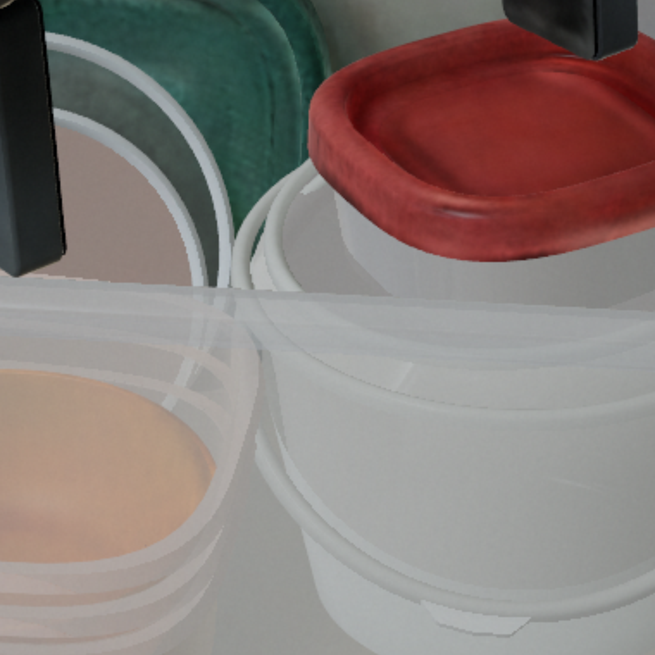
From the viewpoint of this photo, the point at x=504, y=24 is 0.705 metres away.
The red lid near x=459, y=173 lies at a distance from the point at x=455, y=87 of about 0.031 metres.
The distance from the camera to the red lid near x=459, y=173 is 0.672 metres.
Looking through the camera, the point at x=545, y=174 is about 0.671 metres away.
